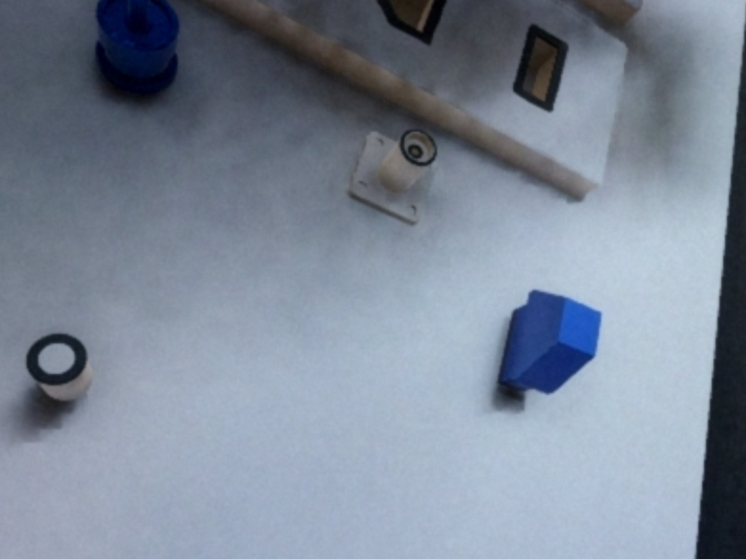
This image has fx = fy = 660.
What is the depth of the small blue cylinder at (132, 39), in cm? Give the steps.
Real size ≈ 1.4 cm
Endpoints: (97, 39), (176, 39)
Size in the image = 176 − 97 = 79 px
Depth = focal length × real size / size in the image = 660 × 1.4 / 79 = 11.7 cm
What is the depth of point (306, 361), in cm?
13.2
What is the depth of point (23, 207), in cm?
11.7
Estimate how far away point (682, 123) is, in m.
0.204
